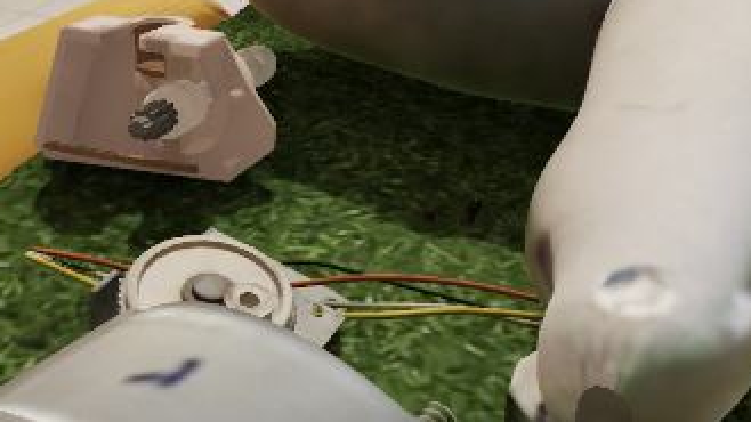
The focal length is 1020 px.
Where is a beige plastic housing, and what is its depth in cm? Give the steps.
Pixel: (154, 92)
Edges: (47, 79), (266, 107)
Span in pixels = √((266 - 47)² + (107 - 79)²) = 221 px
True span ≈ 6.3 cm
Depth = focal length · true span / span in pixels = 1020 · 6.3 / 221 = 29.1 cm
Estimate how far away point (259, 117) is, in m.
0.29
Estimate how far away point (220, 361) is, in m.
0.11
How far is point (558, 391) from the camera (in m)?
0.19
